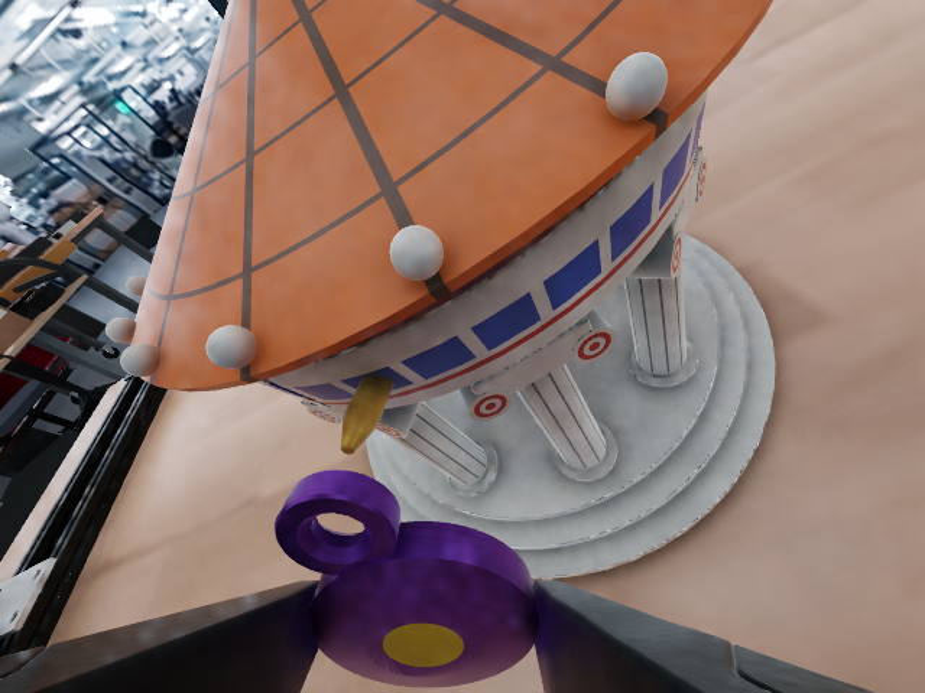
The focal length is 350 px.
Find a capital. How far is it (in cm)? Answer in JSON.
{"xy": [480, 403], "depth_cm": 8.9}
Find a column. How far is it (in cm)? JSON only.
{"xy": [548, 397], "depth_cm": 10.2}
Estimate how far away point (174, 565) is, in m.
0.262
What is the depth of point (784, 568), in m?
0.121
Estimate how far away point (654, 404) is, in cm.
15.1
